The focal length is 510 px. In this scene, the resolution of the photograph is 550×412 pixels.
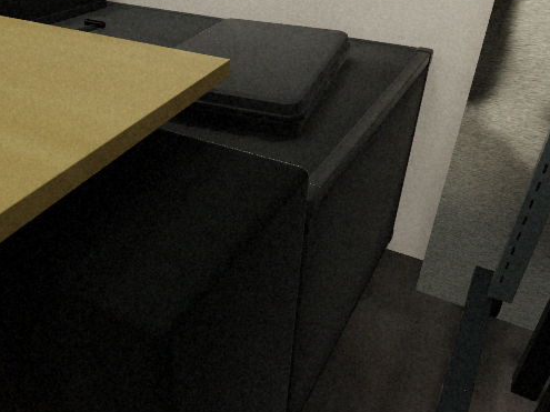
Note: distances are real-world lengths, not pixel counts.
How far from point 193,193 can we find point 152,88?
9.9 centimetres

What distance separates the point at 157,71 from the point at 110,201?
5.26 inches

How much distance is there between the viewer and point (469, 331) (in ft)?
2.911

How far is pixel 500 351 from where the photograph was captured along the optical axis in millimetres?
1000

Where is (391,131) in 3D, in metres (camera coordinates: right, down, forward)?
(0.181, -0.119, 0.823)

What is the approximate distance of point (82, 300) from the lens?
33.7cm

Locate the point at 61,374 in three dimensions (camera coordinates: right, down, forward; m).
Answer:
(-0.179, 0.141, 0.412)

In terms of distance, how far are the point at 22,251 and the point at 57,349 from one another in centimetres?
8.5

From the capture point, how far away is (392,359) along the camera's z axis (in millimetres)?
966

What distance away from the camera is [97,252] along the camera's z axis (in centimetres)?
37.1

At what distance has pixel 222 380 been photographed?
43.6 centimetres

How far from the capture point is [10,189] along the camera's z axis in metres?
0.292

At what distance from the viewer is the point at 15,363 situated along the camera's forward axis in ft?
1.477

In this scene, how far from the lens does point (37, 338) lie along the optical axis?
15.74 inches

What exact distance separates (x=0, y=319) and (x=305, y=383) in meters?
0.484

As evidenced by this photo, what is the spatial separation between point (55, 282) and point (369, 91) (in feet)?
1.865

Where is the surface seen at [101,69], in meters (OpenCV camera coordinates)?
(-0.167, -0.131, 0.469)
